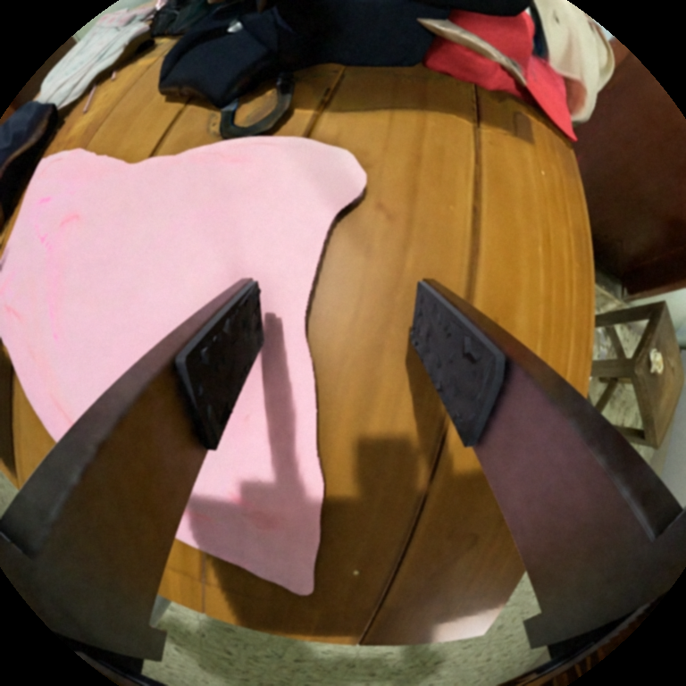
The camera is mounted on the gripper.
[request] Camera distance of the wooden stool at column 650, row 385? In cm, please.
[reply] Around 45.2 centimeters.
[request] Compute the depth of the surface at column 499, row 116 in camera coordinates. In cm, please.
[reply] Somewhere near 13.4 centimeters.
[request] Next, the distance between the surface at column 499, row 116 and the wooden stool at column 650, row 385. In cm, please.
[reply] Roughly 87.8 centimeters.
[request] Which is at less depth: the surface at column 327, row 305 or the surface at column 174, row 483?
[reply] That would be the surface at column 174, row 483.
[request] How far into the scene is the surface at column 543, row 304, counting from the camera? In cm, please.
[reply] That's 12.4 centimeters.
